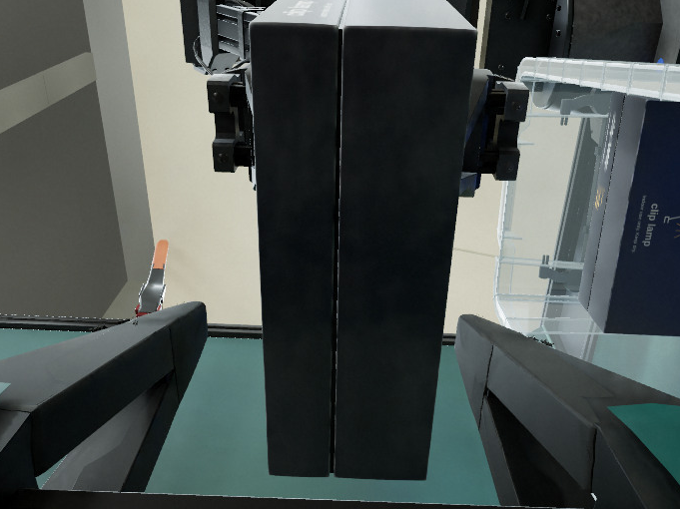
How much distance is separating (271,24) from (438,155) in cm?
5.0

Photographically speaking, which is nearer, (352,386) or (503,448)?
(503,448)

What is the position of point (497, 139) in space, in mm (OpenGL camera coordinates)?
(78, 57, -306)

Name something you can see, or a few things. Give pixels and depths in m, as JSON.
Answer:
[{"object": "black box", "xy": [341, 193], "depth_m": 0.157}]

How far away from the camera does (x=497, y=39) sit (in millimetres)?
551

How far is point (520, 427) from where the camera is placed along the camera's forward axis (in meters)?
0.135

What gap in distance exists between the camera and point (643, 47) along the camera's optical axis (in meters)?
0.504

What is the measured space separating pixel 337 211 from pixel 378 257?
17mm

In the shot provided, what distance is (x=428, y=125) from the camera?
14.8 centimetres

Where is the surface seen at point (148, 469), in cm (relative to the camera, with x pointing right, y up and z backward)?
(-4.0, -4.5, -13.3)

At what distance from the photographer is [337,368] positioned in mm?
184

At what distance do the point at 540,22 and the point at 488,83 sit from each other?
0.305 metres

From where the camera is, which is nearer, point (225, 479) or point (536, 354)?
point (536, 354)

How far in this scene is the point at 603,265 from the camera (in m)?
0.383

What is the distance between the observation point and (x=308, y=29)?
139 millimetres

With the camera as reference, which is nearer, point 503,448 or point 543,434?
point 543,434

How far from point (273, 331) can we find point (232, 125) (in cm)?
16.0

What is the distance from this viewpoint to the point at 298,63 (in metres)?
0.142
